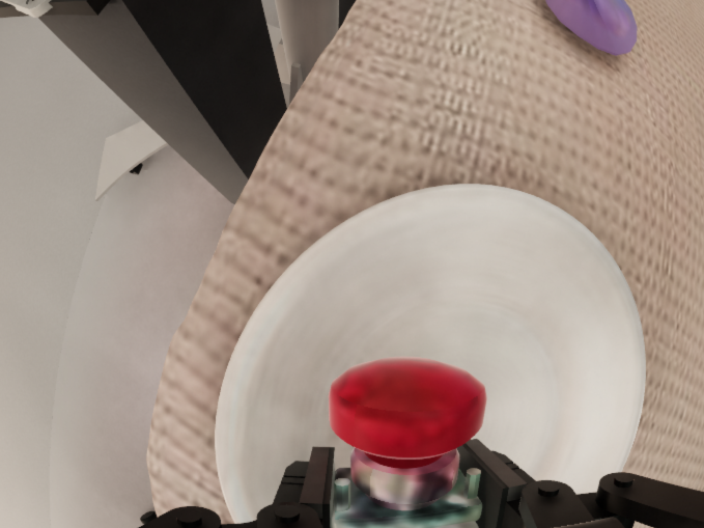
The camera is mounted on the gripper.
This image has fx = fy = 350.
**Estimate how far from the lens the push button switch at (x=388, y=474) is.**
7.0 centimeters

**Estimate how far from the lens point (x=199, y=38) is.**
24.3 centimeters

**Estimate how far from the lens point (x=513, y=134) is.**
14.0 centimeters

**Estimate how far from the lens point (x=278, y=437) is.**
11.0 centimeters

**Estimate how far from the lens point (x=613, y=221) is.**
14.0 centimeters

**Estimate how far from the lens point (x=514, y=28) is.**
14.8 centimeters

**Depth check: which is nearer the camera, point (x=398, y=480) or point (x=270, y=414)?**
Point (x=398, y=480)

